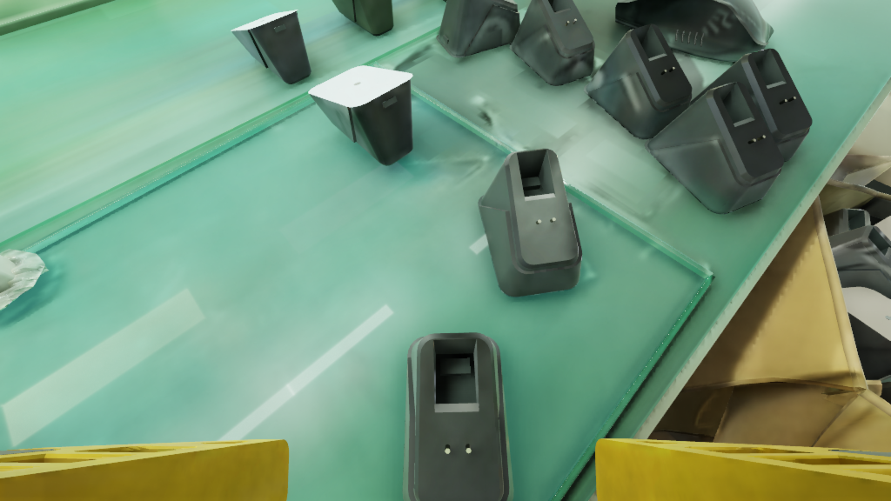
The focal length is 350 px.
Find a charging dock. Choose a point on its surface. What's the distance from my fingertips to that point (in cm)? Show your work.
Where the fingertips would meet: at (439, 468), depth ≈ 7.3 cm
Charging dock: at (447, 410), depth ≈ 11.3 cm
Forward = object depth - fingertip depth = 11.3 - 7.3 = 4.0 cm
Right of the fingertips ≈ 0.2 cm
Down from the fingertips ≈ 0.7 cm
Distance = √(forward² + right² + down²) = √(4.0² + 0.2² + 0.7²) = 4.1 cm
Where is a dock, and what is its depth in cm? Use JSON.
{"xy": [626, 83], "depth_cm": 23.0}
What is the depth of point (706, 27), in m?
0.275
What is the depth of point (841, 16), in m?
0.312
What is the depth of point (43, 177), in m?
0.245
